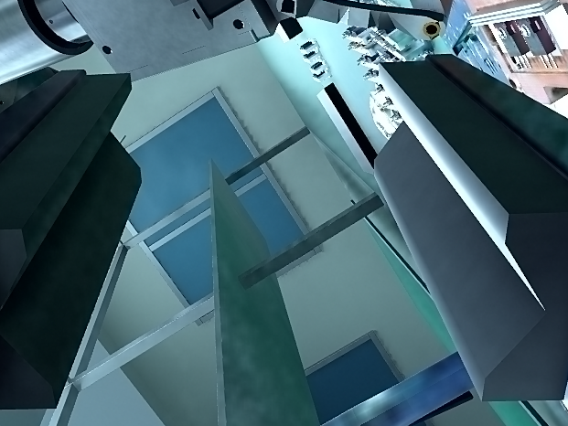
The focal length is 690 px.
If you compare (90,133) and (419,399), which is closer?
(90,133)

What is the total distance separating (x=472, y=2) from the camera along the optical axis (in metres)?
0.41

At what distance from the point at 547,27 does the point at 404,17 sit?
116 millimetres

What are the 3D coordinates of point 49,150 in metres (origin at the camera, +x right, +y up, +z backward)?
(-0.026, 0.007, -0.076)

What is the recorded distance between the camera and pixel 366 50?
833 millimetres

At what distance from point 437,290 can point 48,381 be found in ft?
0.14

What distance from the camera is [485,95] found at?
0.294 feet

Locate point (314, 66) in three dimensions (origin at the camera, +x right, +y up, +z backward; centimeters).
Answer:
(6.1, 30.7, -146.7)

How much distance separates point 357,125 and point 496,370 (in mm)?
1503

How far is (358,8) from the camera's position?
0.26 m

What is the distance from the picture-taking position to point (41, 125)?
0.09m

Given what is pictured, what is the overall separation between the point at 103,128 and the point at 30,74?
357 mm

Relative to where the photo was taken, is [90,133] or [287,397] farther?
[287,397]

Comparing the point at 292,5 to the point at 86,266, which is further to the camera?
the point at 292,5

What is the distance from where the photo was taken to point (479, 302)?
2.82 inches

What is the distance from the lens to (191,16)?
0.908ft

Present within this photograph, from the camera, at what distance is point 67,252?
8.0 centimetres
